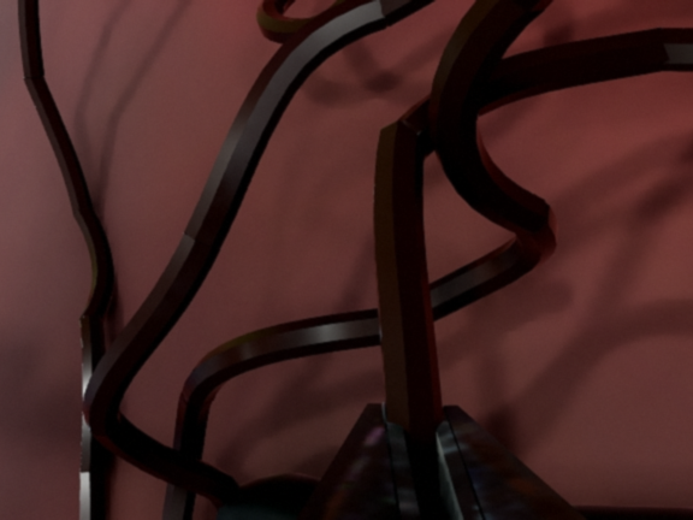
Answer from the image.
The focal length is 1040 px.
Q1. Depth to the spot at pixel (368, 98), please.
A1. 7.0 inches.

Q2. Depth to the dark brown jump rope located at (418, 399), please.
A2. 3.1 inches.

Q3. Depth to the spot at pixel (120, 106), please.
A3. 9.5 inches.

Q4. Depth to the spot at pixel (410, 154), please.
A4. 3.7 inches.

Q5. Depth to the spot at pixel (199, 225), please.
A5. 4.5 inches.

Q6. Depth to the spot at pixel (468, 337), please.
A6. 5.7 inches.

